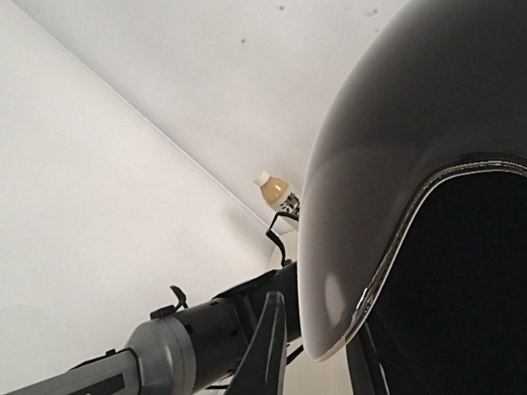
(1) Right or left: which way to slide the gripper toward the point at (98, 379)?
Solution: left
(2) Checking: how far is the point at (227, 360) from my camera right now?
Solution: 26.5 cm
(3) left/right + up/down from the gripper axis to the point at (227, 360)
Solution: left: 5.6 cm, down: 14.6 cm
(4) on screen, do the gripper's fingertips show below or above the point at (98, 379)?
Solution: above
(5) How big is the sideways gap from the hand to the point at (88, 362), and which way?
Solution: left: 14.2 cm
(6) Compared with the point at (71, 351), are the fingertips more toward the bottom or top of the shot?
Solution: top
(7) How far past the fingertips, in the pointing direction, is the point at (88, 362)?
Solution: 6.4 cm
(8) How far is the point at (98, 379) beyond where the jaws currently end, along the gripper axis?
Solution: 4.1 cm
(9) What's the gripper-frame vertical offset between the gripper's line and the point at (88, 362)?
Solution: down: 12.0 cm
